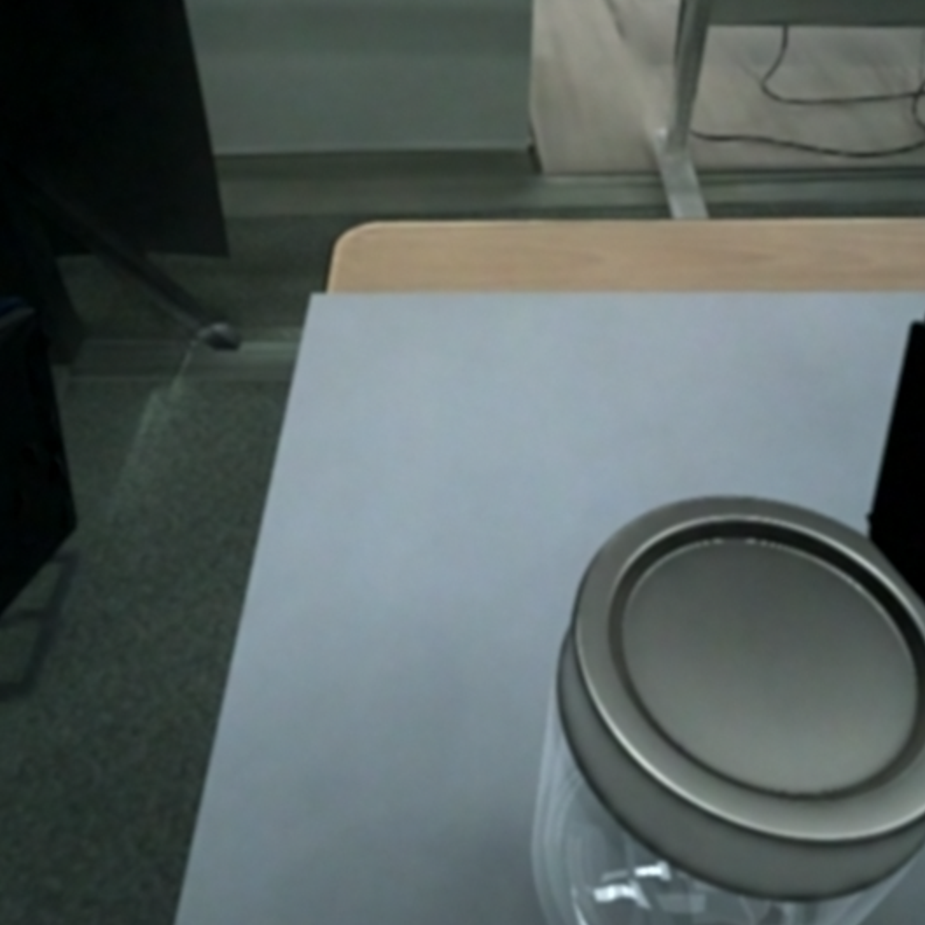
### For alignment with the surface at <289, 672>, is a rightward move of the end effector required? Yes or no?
no

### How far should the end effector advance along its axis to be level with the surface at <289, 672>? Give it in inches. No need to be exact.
5 in

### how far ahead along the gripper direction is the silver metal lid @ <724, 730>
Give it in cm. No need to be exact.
3 cm

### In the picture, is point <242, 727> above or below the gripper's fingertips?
below

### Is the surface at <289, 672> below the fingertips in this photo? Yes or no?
yes

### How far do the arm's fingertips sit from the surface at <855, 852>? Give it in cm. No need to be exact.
10 cm

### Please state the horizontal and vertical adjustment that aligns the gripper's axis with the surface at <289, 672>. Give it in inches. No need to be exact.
left: 2 in, down: 5 in

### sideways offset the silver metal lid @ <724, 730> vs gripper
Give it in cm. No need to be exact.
right: 4 cm

